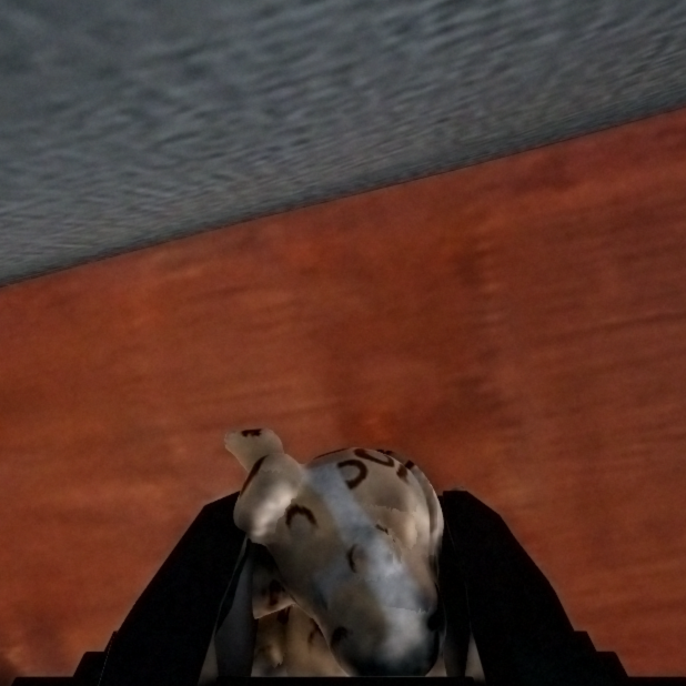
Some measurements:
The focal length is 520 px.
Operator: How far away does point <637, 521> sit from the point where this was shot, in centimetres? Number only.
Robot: 16.0
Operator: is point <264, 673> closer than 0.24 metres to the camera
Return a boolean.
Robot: true
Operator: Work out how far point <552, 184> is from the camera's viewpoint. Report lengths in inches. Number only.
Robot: 5.9
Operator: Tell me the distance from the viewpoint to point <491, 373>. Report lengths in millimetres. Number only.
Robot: 159
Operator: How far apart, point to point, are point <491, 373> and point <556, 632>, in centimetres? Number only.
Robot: 9.1
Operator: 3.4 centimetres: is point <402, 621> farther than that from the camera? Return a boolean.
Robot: true
